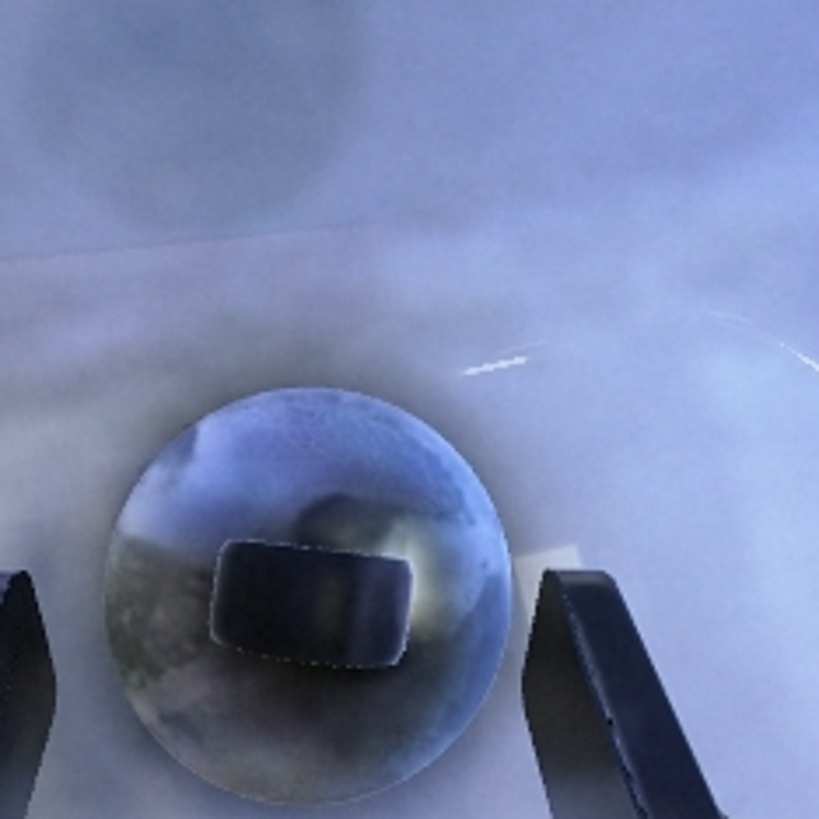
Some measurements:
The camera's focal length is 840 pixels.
| the metal kettle lid at <257, 572> real width | 0.074 m |
